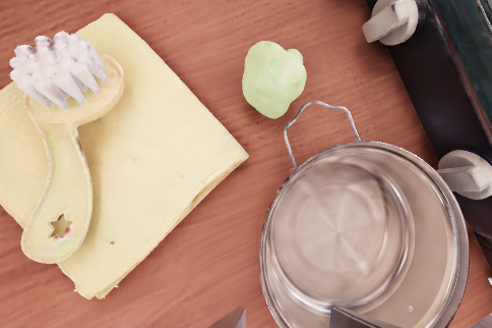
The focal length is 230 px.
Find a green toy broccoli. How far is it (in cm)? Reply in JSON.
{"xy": [269, 95], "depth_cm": 10.8}
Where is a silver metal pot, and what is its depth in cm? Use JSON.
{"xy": [330, 246], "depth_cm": 13.2}
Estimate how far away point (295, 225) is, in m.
0.130
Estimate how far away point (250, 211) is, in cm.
13.0
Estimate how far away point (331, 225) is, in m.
0.133
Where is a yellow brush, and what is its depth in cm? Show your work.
Pixel: (82, 79)
Edge pixels: (63, 31), (79, 248)
Span in pixels = √((79 - 63)² + (248 - 31)²) = 218 px
True span ≈ 9.2 cm
Distance = focal length · true span / span in pixels = 230 · 9.2 / 218 = 9.7 cm
